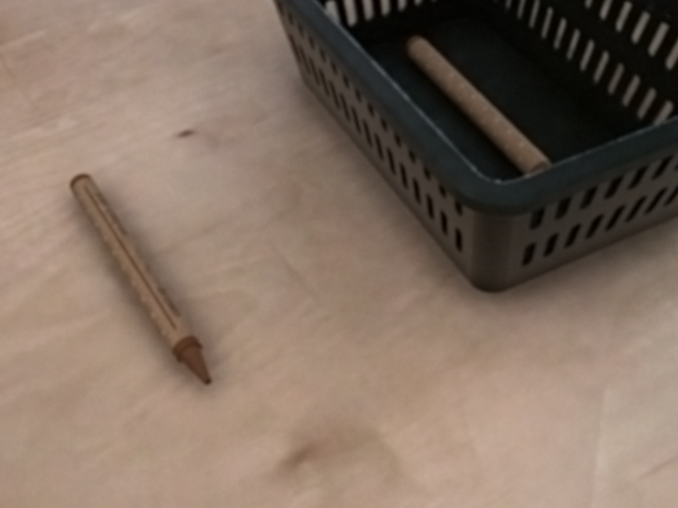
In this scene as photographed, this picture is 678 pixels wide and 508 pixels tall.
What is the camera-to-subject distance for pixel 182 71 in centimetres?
33.7

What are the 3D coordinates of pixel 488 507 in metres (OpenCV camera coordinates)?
(0.035, 0.060, 0.217)

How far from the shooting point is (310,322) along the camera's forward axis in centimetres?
25.5

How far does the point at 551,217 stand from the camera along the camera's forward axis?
0.234m

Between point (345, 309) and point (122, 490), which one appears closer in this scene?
point (122, 490)

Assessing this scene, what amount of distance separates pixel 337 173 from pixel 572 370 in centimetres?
10.1

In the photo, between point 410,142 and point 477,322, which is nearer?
point 410,142

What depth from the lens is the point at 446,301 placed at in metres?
0.259

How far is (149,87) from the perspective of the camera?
0.330m

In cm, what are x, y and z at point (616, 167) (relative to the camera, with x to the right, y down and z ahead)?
(6.4, -2.0, 21.1)

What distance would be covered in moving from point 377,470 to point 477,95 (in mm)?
139

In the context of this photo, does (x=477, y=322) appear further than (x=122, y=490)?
Yes

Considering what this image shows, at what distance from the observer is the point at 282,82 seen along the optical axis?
33.1 centimetres

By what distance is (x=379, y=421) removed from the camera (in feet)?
0.764

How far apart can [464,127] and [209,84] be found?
0.095m

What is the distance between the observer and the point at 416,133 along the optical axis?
219mm

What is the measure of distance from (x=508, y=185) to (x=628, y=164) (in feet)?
0.099
